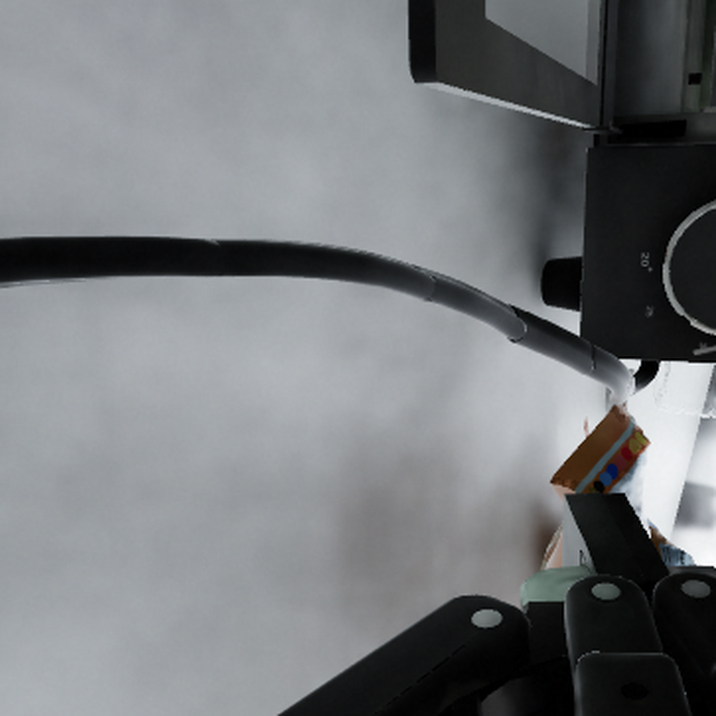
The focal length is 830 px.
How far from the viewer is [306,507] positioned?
177mm

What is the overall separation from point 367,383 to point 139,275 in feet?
0.395

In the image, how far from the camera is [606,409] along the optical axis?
41.1 centimetres

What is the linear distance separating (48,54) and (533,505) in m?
0.251

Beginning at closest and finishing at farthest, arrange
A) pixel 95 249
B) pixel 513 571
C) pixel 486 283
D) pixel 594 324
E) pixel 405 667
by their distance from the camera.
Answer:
1. pixel 95 249
2. pixel 405 667
3. pixel 486 283
4. pixel 594 324
5. pixel 513 571

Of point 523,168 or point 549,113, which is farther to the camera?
point 523,168

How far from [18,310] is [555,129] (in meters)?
0.236

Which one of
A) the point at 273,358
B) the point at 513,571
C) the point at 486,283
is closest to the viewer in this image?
the point at 273,358

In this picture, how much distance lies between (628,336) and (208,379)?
0.173m

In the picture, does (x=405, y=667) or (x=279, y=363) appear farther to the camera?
(x=279, y=363)

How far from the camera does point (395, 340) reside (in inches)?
8.15

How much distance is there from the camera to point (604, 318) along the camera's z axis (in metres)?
0.276

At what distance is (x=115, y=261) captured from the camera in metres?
0.076

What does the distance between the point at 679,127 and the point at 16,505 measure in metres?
0.229

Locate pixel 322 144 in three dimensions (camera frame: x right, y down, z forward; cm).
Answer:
(-0.7, -4.2, 17.3)

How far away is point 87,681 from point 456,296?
80 millimetres

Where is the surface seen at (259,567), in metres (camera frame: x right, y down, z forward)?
(-0.019, 0.041, 0.163)

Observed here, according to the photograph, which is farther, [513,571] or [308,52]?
[513,571]

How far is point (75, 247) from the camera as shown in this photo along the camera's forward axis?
2.93 inches

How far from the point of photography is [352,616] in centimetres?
19.7

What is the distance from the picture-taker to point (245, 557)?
15.9cm

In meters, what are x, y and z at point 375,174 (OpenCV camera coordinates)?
(0.005, -0.041, 0.193)

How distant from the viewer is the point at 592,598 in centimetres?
11.4
